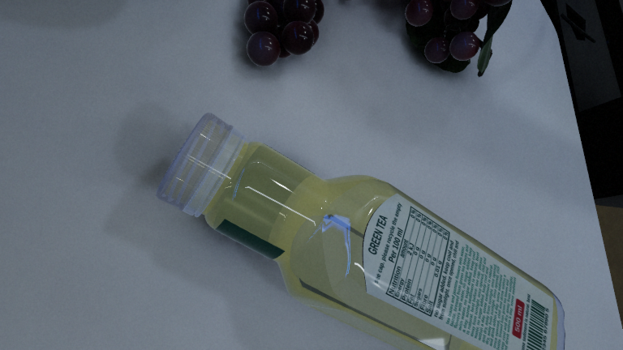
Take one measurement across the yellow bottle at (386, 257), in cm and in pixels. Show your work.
Physical size ≈ 6.5 cm
Edge pixels: (346, 324), (420, 203)
Size in pixels = √((420 − 346)² + (324 − 203)²) = 142 px
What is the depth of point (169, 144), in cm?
16.9
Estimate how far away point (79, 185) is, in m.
0.149
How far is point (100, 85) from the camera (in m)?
0.162
